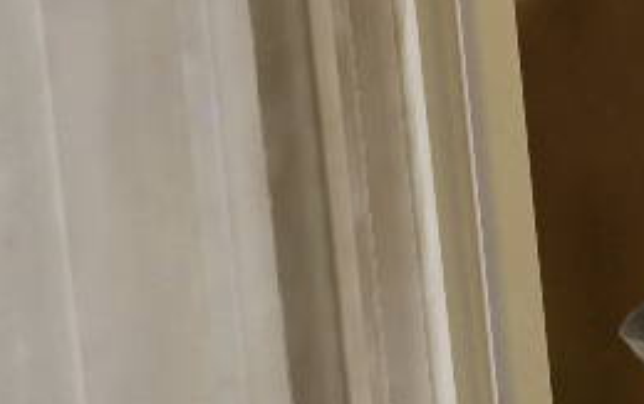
The camera sees the surface at (x=414, y=368) at a depth of 30.7 inches.
Seen from the camera, the surface at (x=105, y=95) lies at a depth of 18.4 inches.
Seen from the camera, the surface at (x=325, y=164) lies at a depth of 29.0 inches.
